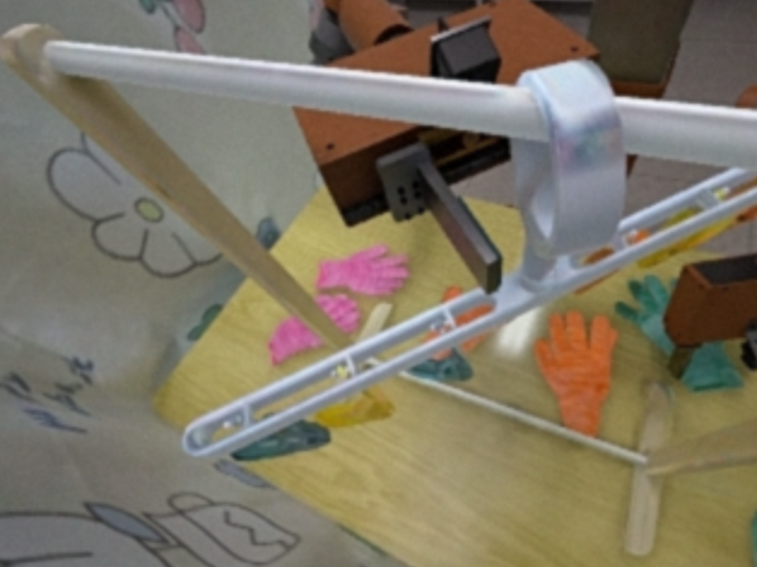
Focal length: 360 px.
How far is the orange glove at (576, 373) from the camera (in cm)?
48.3
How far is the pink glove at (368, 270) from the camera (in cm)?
66.9
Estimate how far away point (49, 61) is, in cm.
17.6
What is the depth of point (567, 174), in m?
0.095
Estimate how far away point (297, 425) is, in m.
0.211
